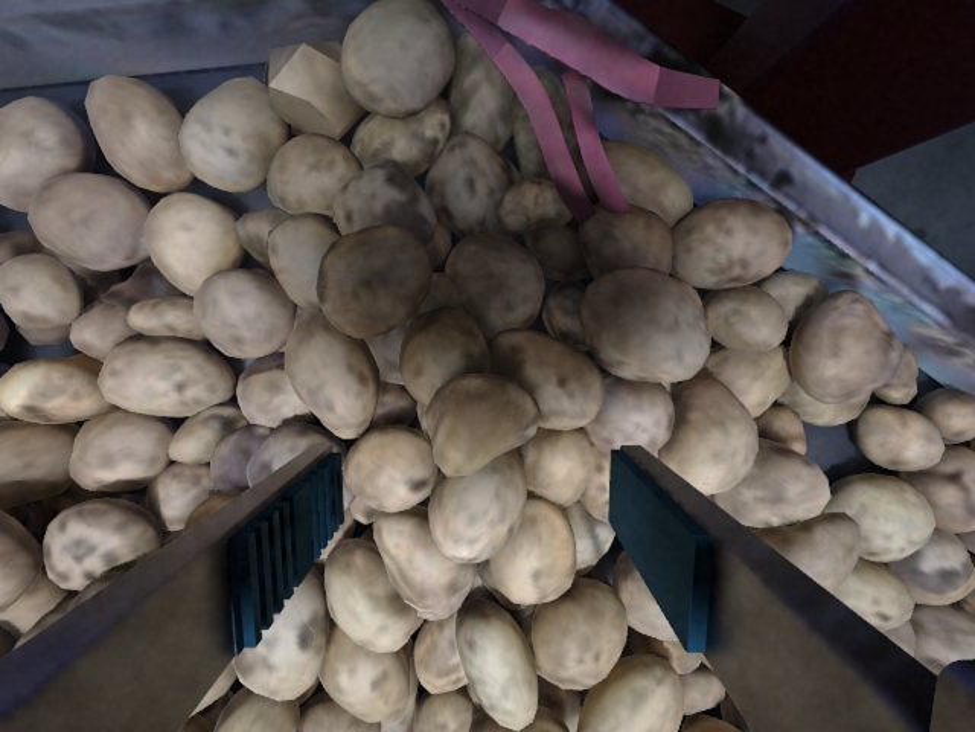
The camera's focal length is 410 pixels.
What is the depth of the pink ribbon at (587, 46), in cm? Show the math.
True size ≈ 1.8 cm
Edge pixels: (576, 71), (597, 26)
Size in the image = sqrt((597 - 576)^2 + (71 - 26)^2) = 50 px
Distance = focal length * true size / size in the image = 410 * 1.8 / 50 = 14.8 cm
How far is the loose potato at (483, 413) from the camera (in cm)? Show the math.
True size ≈ 4.3 cm
Edge pixels: (432, 444), (525, 388)
Size in the image = sqrt((525 - 432)^2 + (444 - 388)^2) = 109 px
Distance = focal length * true size / size in the image = 410 * 4.3 / 109 = 16.2 cm
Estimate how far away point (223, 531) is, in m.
0.068
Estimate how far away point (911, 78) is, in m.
0.267
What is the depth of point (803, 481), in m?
0.190
